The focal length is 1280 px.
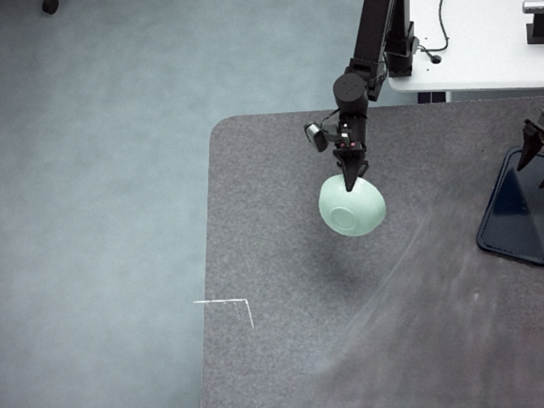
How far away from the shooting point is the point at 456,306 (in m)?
2.552

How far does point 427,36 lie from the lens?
2936 mm

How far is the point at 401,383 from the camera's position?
2471mm

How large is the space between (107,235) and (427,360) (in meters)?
1.408

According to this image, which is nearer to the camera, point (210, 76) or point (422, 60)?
point (422, 60)

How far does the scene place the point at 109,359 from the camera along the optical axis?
342.5cm

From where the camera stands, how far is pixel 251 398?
248.5 cm

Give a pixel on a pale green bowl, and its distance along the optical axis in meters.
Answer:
[355,207], 2.467 meters

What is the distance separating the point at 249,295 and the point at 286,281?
0.080 meters

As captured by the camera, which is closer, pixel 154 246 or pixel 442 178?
pixel 442 178

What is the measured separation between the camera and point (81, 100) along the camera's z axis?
12.904ft

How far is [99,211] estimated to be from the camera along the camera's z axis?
369.6 centimetres

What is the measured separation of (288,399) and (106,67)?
1.808 metres

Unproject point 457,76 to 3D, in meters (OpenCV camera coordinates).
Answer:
(0.417, -0.287, 2.867)

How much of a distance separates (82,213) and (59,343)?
16.58 inches

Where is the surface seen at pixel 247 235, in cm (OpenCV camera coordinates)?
(-5.1, 6.5, 269.5)

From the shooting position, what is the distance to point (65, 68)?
4013 millimetres

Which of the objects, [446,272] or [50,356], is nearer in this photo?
[446,272]
